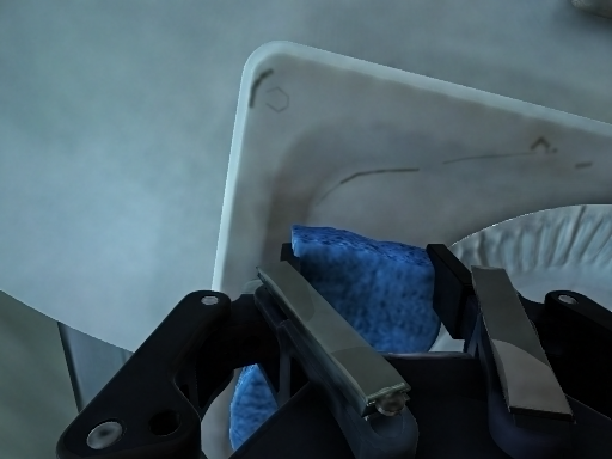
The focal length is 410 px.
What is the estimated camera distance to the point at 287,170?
0.605 feet

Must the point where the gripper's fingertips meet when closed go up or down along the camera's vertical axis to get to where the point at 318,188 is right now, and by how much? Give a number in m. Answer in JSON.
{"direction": "up", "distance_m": 0.033}

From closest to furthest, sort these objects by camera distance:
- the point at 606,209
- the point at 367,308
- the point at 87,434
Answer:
the point at 87,434 → the point at 367,308 → the point at 606,209

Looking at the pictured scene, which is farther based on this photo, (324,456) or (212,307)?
(212,307)

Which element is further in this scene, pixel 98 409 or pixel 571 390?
pixel 571 390

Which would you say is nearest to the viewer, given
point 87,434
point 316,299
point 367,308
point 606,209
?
point 87,434

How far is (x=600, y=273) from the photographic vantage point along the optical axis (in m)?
0.21

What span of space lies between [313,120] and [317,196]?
0.117ft

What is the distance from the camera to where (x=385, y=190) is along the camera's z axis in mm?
192

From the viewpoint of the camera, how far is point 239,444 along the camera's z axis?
0.18 m

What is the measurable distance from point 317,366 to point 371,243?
8.5 cm

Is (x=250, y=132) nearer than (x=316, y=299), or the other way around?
(x=316, y=299)

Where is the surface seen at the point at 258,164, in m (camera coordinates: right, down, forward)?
(-0.021, -0.029, 0.182)

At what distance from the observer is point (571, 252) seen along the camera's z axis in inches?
7.83

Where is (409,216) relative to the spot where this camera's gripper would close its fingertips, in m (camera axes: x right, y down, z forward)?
(0.027, -0.019, 0.025)

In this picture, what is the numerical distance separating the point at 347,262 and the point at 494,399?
82 millimetres

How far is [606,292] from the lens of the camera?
21.1 cm

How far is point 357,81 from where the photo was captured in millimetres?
171

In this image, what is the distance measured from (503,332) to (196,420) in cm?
6.5

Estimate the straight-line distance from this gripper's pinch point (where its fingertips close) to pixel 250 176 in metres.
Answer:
0.06

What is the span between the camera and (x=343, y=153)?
0.18 m

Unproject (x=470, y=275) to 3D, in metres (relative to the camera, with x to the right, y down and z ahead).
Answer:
(0.056, 0.016, 0.139)

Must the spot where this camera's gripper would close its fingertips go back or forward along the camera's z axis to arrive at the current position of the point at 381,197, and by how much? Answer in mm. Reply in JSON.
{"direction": "forward", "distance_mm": 22}

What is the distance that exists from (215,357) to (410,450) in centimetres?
6.6

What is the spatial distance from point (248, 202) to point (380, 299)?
7.4 cm

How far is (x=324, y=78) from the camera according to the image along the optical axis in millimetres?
170

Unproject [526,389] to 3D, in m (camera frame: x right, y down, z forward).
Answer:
(0.038, 0.028, 0.071)
